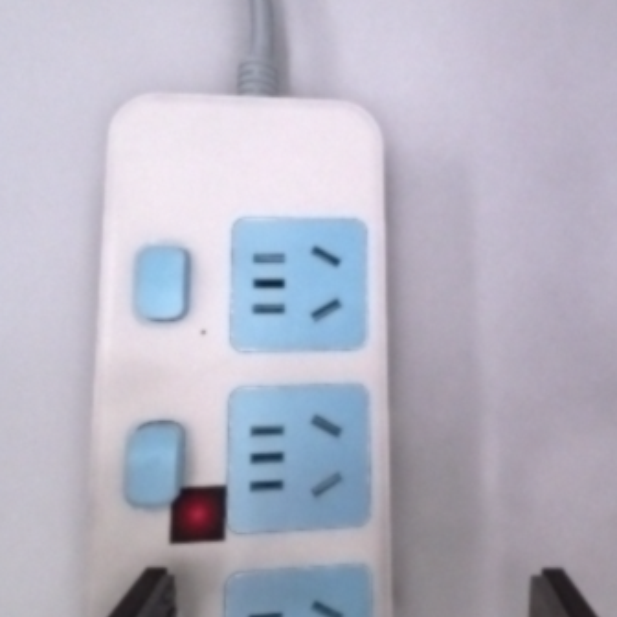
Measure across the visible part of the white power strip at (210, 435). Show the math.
Physical size ≈ 6.9 cm
Endpoints: (91, 438), (388, 433)
Size in pixels = √((388 − 91)² + (438 − 433)²) = 297 px
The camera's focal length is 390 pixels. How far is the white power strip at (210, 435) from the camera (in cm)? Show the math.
Depth = focal length × physical size / size in pixels = 390 × 6.9 / 297 = 9.1 cm
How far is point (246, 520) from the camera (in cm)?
9.2
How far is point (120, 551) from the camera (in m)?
0.089
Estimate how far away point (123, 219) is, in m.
0.096
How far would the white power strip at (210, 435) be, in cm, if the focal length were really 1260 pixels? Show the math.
Depth = focal length × physical size / size in pixels = 1260 × 6.9 / 297 = 29.3 cm
